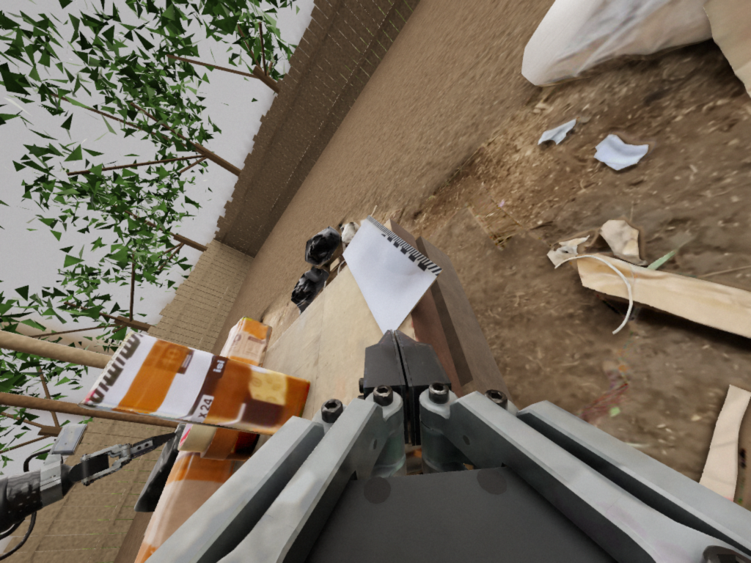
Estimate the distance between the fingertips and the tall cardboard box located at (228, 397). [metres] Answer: ~0.387 m
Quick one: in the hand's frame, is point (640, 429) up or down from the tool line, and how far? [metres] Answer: down by 0.198 m
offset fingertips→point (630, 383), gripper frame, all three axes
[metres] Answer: right by 0.354 m; down by 0.160 m; forward by 0.195 m
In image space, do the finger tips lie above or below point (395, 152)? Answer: below
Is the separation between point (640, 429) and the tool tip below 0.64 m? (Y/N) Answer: Y
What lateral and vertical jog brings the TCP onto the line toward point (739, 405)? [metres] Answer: right by 0.394 m; down by 0.136 m
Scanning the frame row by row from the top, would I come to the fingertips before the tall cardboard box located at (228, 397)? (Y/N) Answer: Y
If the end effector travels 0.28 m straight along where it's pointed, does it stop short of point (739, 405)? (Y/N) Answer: N
